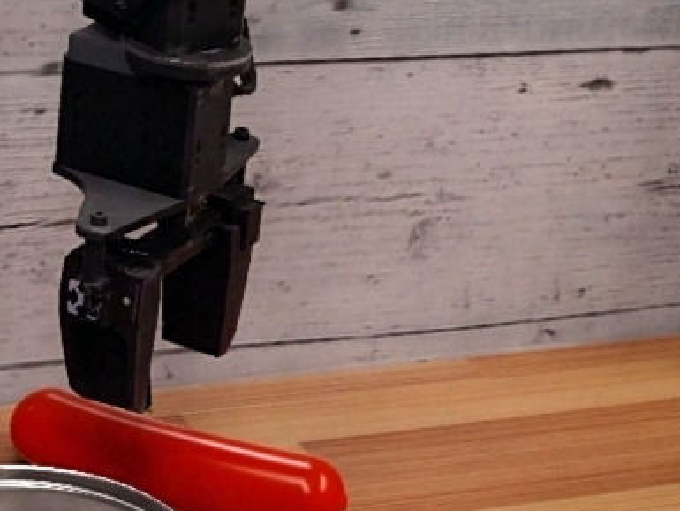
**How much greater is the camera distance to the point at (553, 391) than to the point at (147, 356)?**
Relative to the point at (147, 356), the point at (553, 391) is further back by 17.6 centimetres.

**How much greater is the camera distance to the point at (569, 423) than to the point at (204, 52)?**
Relative to the point at (204, 52), the point at (569, 423) is further back by 16.4 centimetres.

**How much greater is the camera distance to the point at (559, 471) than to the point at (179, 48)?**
Relative to the point at (179, 48), the point at (559, 471) is further back by 13.5 centimetres.

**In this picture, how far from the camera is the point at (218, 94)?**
The camera sees the point at (218, 94) at a depth of 85.8 centimetres.

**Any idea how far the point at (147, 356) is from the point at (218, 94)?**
distance from the point at (147, 356) to the point at (218, 94) is roughly 8.1 centimetres

